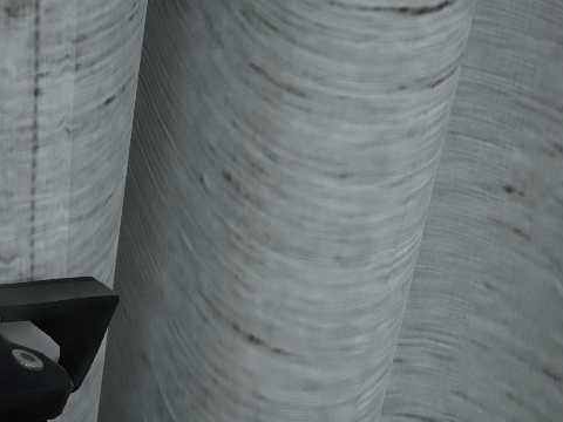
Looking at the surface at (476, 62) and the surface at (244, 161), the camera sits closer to the surface at (244, 161).
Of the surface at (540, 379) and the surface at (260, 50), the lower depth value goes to the surface at (260, 50).
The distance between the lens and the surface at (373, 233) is 0.408 metres.
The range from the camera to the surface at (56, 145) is 0.361 metres.
